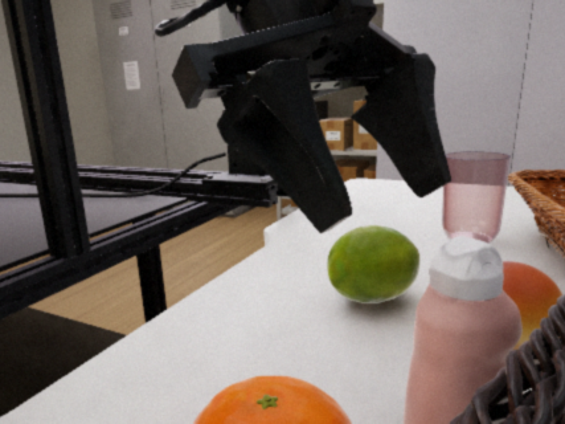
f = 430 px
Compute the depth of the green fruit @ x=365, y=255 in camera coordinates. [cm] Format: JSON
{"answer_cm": 33.7}
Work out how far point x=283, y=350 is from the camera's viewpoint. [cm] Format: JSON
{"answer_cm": 30.8}
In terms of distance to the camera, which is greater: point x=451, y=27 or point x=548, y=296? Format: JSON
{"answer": "point x=451, y=27"}
